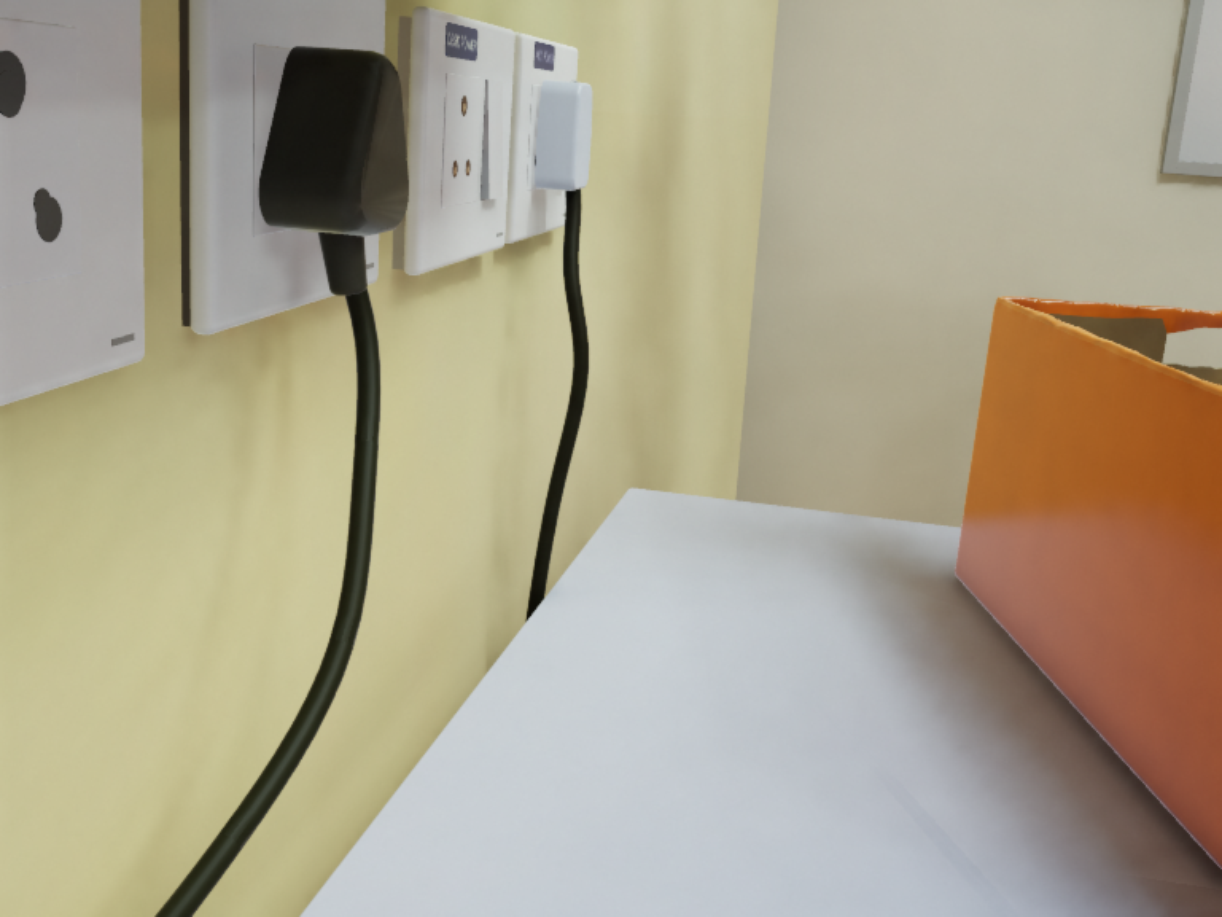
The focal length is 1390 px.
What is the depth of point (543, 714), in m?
0.532
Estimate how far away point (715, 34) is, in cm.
133.2
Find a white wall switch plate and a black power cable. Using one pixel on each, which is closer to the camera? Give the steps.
White wall switch plate: at (492, 120), depth: about 53.2 cm
Black power cable: at (287, 755), depth: about 31.5 cm
Depths: 31.5 < 53.2
Closer: black power cable
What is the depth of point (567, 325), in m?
0.775
